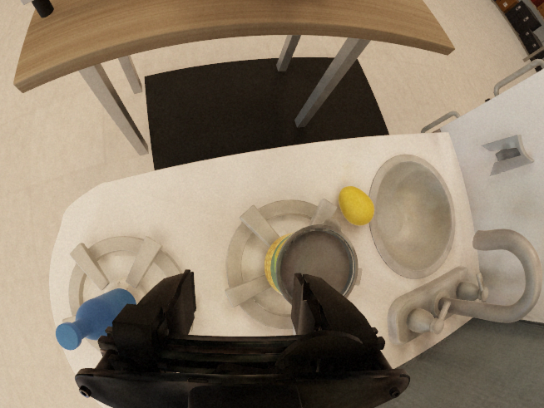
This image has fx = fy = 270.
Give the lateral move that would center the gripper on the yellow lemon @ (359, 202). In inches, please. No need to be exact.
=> 4 inches right.
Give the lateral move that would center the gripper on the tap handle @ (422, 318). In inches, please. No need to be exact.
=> 8 inches right.
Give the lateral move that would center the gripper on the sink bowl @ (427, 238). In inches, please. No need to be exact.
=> 10 inches right.
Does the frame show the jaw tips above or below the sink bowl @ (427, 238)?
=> Below.
